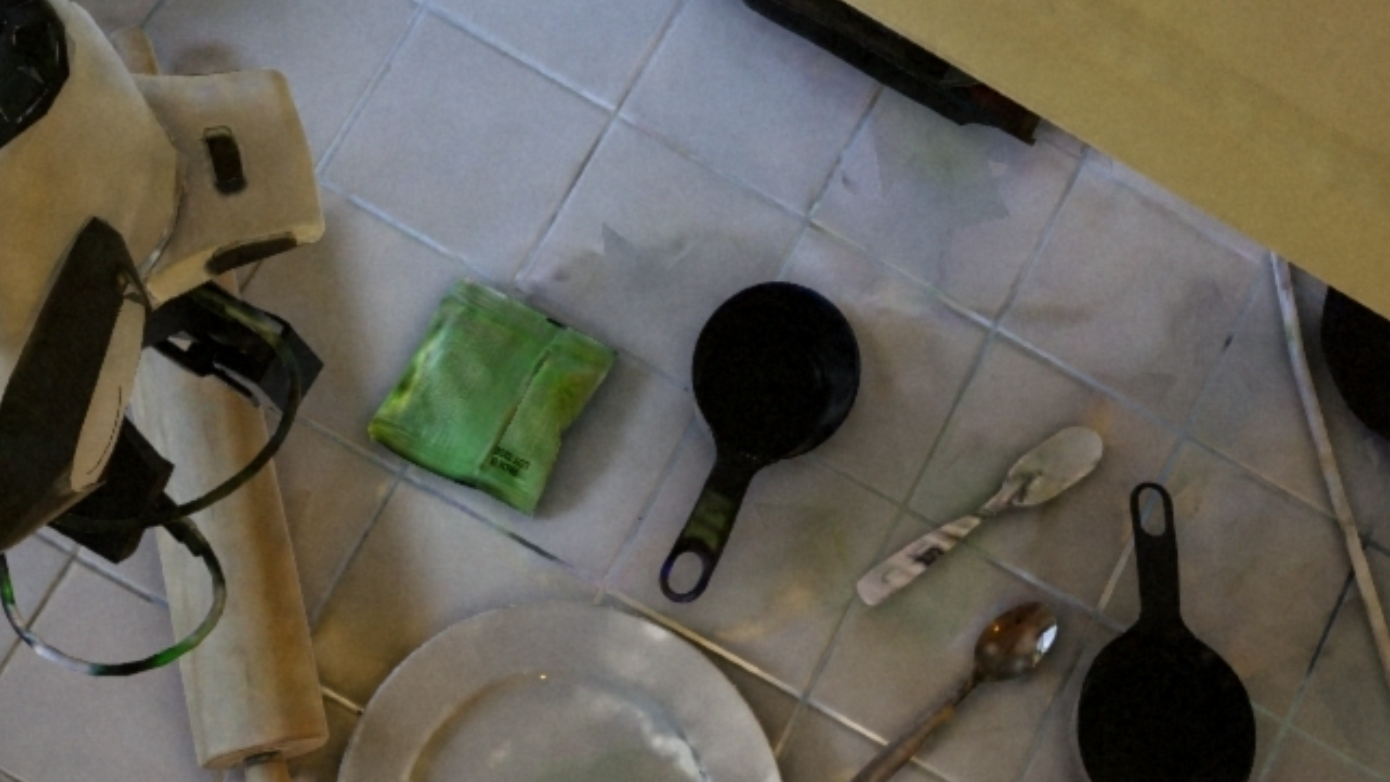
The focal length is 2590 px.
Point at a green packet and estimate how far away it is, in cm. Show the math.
Location: (518, 391)
Endpoints: (444, 478), (536, 310)
Span in pixels = sqrt((536 - 444)^2 + (478 - 310)^2) = 192 px
True span ≈ 9.7 cm
Depth = focal length * true span / span in pixels = 2590 * 9.7 / 192 = 130.8 cm
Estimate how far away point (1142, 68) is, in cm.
77.4
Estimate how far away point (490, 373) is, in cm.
124.9
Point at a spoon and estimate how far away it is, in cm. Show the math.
Location: (1068, 458)
Endpoints: (859, 595), (1099, 435)
Span in pixels = sqrt((1099 - 859)^2 + (595 - 435)^2) = 288 px
True span ≈ 15.3 cm
Depth = focal length * true span / span in pixels = 2590 * 15.3 / 288 = 137.6 cm
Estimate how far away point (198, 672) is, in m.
1.156
